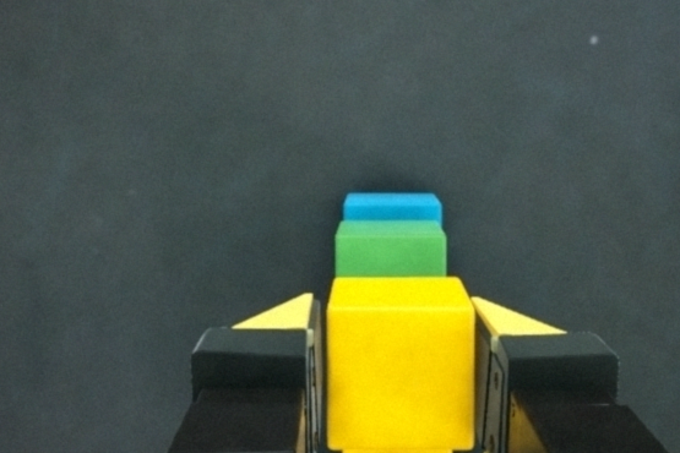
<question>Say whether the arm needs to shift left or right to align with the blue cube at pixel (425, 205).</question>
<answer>Right.</answer>
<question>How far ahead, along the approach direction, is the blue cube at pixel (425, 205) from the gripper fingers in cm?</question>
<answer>6.1 centimeters.</answer>
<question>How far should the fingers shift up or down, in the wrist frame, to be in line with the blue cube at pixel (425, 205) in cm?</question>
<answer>2.5 centimeters up.</answer>
